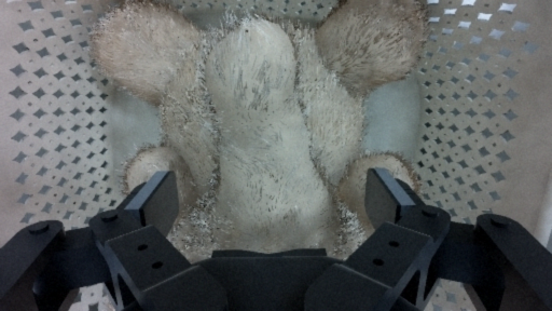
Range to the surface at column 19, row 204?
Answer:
Close to 0.182 meters.
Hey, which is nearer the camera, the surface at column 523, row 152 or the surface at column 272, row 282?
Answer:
That's the surface at column 272, row 282.
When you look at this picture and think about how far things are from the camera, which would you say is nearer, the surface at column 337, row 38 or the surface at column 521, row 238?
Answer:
The surface at column 521, row 238 is closer.
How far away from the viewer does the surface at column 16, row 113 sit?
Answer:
The camera is 0.269 meters from the surface at column 16, row 113.
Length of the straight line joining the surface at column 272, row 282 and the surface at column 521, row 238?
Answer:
I'd say 0.070 meters.
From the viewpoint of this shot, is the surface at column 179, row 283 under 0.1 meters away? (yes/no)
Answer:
yes
